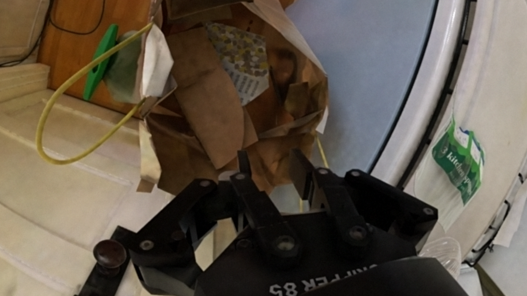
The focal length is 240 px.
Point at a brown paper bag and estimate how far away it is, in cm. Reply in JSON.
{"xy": [203, 82], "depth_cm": 31.4}
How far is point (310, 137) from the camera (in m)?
0.30
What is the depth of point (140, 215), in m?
0.51
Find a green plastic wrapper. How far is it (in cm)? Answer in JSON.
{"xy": [452, 166], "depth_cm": 13.8}
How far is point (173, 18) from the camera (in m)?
0.27
